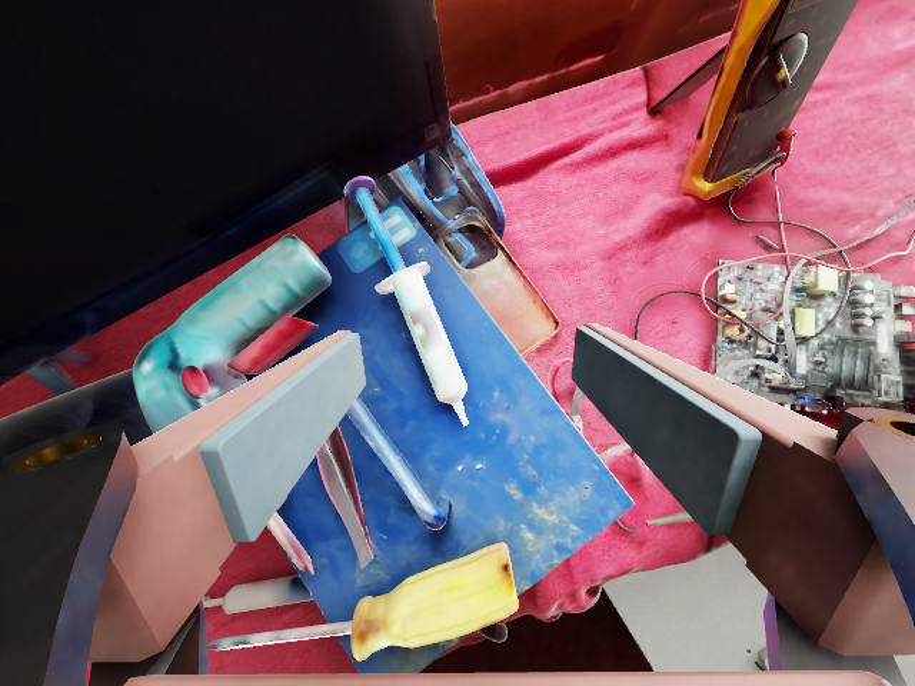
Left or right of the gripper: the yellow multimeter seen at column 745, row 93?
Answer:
Right.
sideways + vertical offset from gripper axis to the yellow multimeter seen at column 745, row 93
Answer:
Right: 238 millimetres and up: 162 millimetres.
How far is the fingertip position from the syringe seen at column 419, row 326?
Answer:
Approx. 59 millimetres.
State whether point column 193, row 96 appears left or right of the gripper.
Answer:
Left.
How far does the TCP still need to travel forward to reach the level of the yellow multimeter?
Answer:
Approx. 191 millimetres.
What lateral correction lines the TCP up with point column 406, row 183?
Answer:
Left: 61 millimetres.
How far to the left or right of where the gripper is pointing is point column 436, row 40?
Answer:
Left: 20 millimetres.
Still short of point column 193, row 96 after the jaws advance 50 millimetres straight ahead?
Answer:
Yep.
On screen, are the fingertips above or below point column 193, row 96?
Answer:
Below.
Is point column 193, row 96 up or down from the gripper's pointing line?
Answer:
Up.
